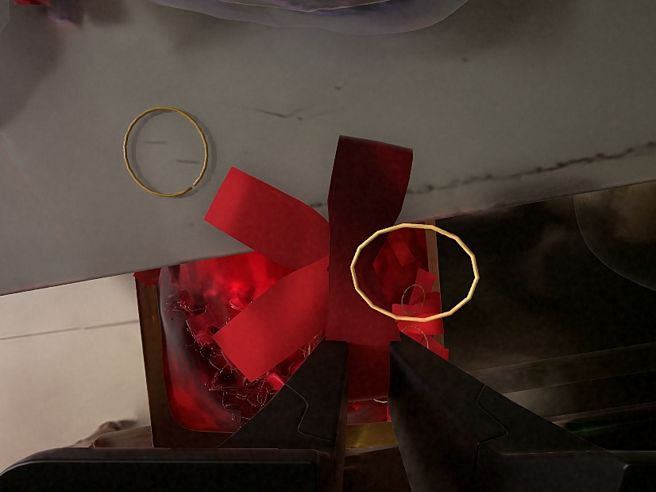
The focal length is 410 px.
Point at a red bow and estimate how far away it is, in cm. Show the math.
Pixel: (331, 265)
Edge pixels: (335, 151), (351, 402)
Apparent size = sqrt((351 - 335)**2 + (402 - 151)**2) = 252 px
True size ~ 5.9 cm
Depth = focal length * true size / apparent size = 410 * 5.9 / 252 = 9.6 cm
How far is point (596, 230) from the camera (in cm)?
59.0
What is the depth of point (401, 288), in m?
0.346
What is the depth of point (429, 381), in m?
0.074
